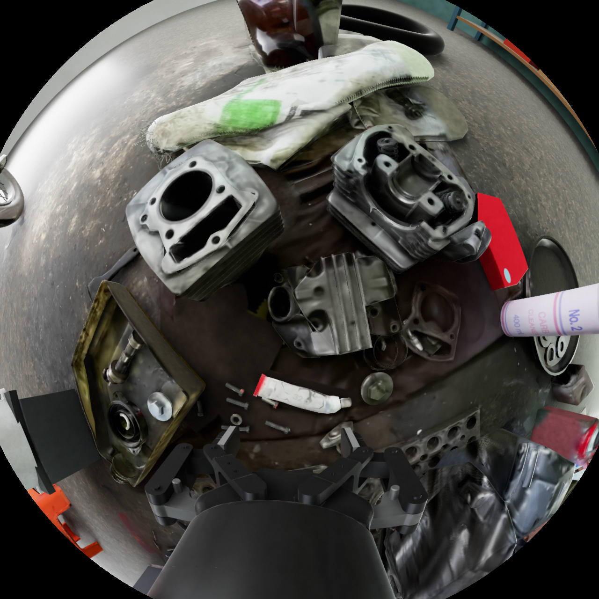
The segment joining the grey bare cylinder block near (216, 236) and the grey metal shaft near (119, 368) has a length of 23.1 centimeters.
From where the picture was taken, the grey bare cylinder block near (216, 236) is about 17.5 centimeters away.
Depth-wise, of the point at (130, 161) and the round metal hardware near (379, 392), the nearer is the round metal hardware near (379, 392).
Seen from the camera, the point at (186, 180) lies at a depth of 20.0 centimeters.
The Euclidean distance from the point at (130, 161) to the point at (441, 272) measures 57.6 centimeters.
